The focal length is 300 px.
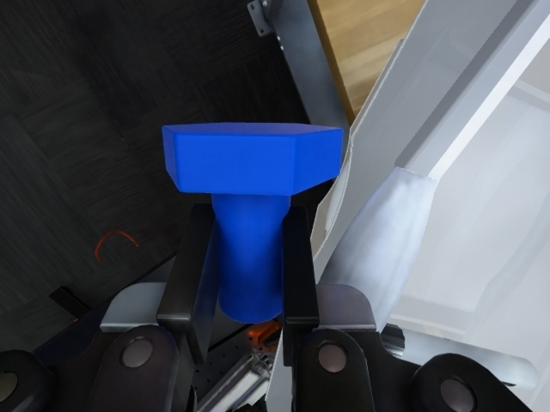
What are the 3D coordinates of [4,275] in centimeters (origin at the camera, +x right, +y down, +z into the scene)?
(-105.9, 27.1, 118.0)

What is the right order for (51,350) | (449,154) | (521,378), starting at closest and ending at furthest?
(449,154), (521,378), (51,350)

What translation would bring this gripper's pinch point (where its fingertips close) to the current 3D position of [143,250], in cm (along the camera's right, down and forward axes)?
(-50.7, 16.6, 108.8)

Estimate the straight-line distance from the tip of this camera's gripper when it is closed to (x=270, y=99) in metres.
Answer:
0.991

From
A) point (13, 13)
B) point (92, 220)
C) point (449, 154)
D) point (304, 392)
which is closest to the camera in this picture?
point (304, 392)

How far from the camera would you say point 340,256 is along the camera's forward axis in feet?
0.286

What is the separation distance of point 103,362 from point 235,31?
1.058m

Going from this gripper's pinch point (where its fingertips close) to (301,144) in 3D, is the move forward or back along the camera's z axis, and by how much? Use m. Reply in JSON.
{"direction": "back", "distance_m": 0.031}

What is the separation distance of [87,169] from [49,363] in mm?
776

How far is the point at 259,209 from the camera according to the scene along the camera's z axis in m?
0.077

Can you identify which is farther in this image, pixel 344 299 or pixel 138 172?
pixel 138 172

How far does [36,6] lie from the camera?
2.887ft

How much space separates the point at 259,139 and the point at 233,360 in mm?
470

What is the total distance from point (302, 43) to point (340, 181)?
0.814 meters

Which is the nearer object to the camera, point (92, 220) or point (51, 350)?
point (51, 350)

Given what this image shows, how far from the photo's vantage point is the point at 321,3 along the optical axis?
12.15 inches

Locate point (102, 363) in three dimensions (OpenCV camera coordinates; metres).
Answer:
(-0.028, 0.026, 0.050)

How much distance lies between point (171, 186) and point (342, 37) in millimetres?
905

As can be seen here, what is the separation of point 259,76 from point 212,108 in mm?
186

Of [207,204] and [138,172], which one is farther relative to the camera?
[138,172]

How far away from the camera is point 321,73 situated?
94.3cm

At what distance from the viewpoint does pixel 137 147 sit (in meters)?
1.041

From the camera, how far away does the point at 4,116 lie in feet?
3.210

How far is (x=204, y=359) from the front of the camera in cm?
7.1

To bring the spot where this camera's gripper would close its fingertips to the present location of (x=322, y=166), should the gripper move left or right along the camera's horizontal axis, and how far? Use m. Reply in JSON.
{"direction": "right", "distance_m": 0.019}

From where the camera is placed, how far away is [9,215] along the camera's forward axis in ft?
3.599

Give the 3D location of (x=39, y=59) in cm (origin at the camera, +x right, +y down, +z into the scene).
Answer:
(-72.7, -45.1, 92.8)
